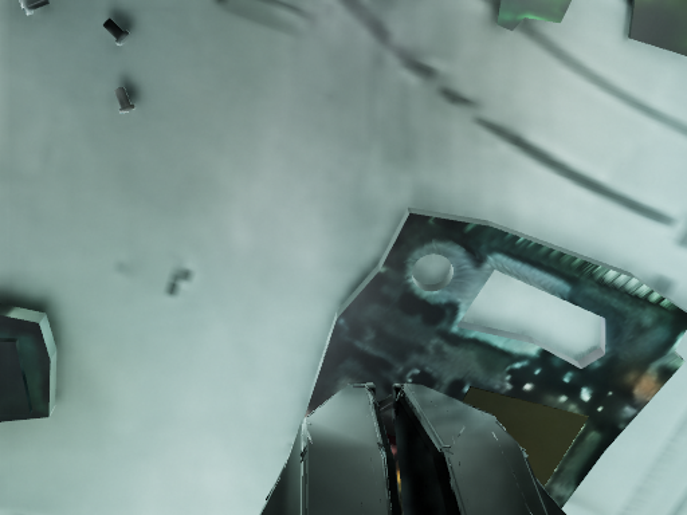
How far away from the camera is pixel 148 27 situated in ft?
0.348

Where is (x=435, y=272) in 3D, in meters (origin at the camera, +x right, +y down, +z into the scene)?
(0.015, 0.002, 0.123)

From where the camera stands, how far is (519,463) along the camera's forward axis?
68mm

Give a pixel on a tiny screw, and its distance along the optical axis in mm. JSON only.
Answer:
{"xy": [112, 26], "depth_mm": 104}

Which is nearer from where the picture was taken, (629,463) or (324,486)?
(324,486)

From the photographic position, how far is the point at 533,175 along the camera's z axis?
117 millimetres

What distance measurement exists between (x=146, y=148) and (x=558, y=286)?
0.067 m

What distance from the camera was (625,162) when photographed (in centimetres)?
11.6

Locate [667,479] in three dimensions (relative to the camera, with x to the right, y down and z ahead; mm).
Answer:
(60, 41, 142)

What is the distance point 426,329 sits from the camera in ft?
0.404

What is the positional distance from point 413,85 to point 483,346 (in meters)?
0.044

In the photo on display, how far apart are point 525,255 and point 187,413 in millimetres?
63

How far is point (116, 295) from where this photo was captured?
0.123 m

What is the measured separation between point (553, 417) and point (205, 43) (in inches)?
3.27

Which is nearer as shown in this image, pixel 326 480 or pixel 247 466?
pixel 326 480

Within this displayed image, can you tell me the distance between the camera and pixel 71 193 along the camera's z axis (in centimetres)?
11.6

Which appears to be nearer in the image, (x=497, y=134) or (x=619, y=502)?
(x=497, y=134)

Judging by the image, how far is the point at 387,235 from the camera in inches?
4.73
